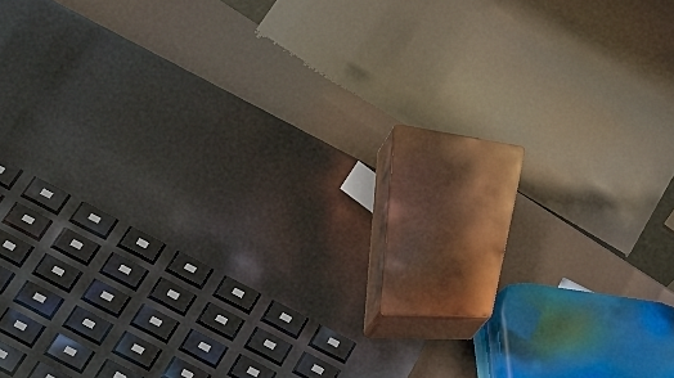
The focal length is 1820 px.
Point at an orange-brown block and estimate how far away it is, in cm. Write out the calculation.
Position in the image: (418, 179)
Edge pixels: (418, 339), (454, 133)
Apparent size = √((454 - 418)² + (339 - 133)²) = 209 px
Real size ≈ 9.3 cm
Depth = focal length × real size / apparent size = 1820 × 9.3 / 209 = 81.0 cm
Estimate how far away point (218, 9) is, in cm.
83.5
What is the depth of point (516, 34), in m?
0.87
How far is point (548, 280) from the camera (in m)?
0.82
